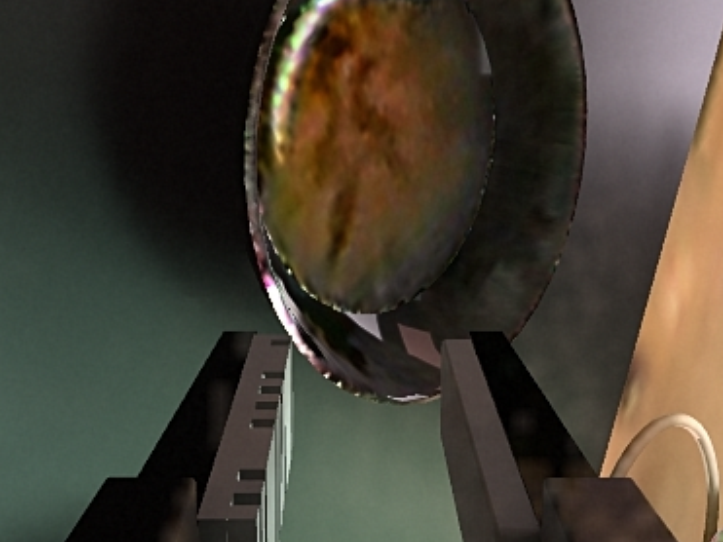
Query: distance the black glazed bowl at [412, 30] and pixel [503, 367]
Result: 9.0 cm.
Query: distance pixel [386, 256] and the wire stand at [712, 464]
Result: 18.2 cm.
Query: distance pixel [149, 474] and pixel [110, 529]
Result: 1.6 cm.
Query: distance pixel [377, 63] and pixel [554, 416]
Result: 9.5 cm.
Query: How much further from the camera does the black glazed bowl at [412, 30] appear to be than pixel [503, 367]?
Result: 7.4 cm.
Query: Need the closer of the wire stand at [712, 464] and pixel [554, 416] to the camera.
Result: Pixel [554, 416].
